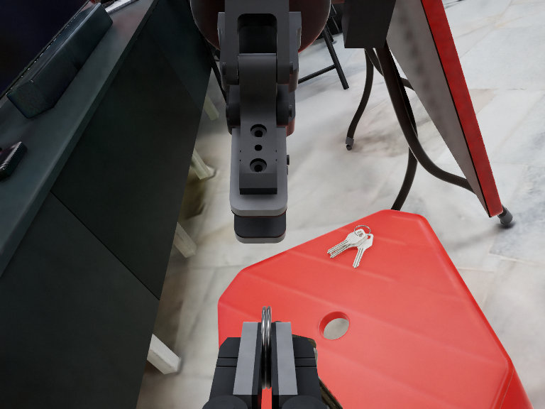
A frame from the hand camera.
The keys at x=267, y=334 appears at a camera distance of 15.1 cm.
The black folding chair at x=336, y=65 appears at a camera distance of 172.3 cm.
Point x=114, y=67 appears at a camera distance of 112.3 cm.
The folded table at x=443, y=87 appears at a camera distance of 64.5 cm.
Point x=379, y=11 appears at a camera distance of 27.6 cm.
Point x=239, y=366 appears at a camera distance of 13.7 cm.
